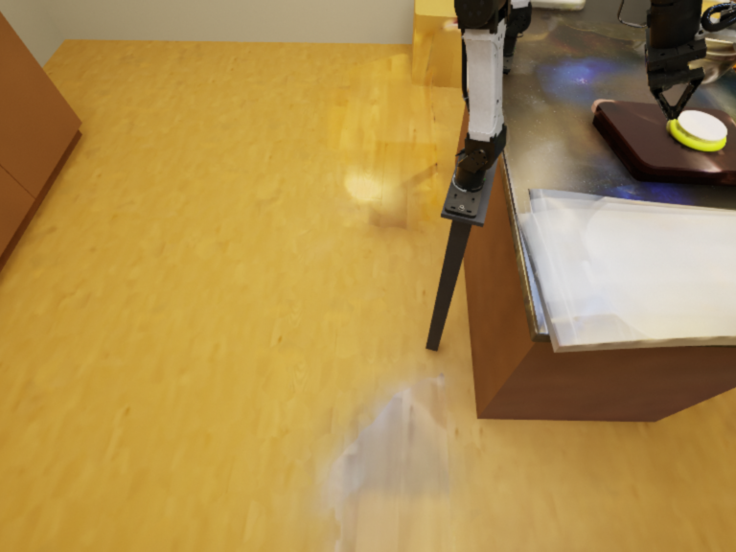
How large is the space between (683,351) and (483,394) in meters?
0.657

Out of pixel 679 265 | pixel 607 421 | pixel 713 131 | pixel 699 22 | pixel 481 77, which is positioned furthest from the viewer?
pixel 607 421

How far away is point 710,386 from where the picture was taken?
1.037 metres

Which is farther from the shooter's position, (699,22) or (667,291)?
(667,291)

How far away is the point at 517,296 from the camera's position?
100.6 cm

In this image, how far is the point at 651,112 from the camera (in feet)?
3.028

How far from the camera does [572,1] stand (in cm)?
135.3

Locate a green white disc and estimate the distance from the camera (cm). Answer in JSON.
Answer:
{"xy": [703, 129], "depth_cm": 83.0}

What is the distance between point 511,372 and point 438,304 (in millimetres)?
347

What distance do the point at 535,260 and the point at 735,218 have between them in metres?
0.496

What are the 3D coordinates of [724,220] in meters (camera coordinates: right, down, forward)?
(0.801, -0.122, 0.770)

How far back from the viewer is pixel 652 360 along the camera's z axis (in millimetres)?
907

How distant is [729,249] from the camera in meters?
0.715

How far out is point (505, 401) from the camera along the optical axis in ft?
4.078

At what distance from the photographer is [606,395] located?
3.763 feet

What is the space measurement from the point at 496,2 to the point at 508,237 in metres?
0.666

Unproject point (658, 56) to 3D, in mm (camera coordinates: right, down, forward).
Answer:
(394, -294, 474)

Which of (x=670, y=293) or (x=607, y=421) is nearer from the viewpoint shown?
(x=670, y=293)
